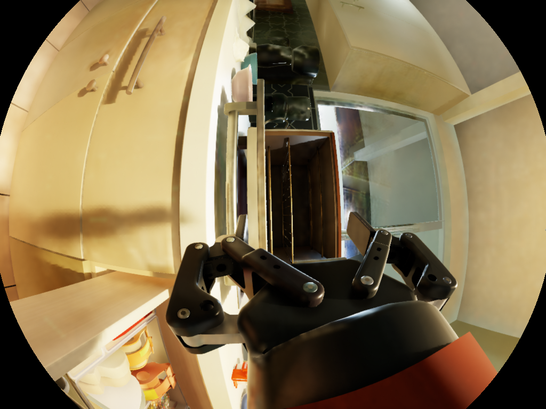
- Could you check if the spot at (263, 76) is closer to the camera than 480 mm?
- no
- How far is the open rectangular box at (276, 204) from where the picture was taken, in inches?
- Somewhere near 28.8 in.
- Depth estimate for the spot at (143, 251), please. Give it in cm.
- It's about 22.6 cm away.
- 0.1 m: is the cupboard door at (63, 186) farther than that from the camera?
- yes
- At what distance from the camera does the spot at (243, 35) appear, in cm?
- About 44.9 cm.
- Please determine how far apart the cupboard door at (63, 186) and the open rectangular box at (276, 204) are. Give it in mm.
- About 673 mm, straight-line.
